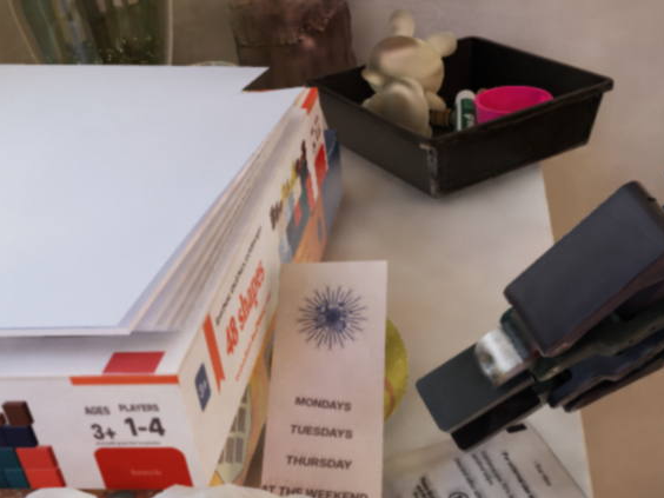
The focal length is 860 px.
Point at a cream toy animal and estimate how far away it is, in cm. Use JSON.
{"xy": [397, 57], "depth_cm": 65.6}
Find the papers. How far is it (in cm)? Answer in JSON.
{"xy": [123, 210], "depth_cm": 33.1}
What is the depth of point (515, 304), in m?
0.288
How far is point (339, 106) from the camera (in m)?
0.632
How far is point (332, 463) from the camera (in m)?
0.334
